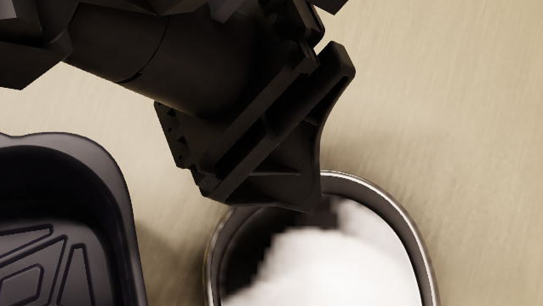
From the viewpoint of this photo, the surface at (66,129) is 906 millimetres away.
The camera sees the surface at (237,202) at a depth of 809 millimetres.
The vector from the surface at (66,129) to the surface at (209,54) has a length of 180 millimetres.
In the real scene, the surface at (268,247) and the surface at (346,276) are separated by 46 millimetres, point to point.
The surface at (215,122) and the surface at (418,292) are 168 millimetres apart.
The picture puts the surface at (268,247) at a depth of 880 millimetres.
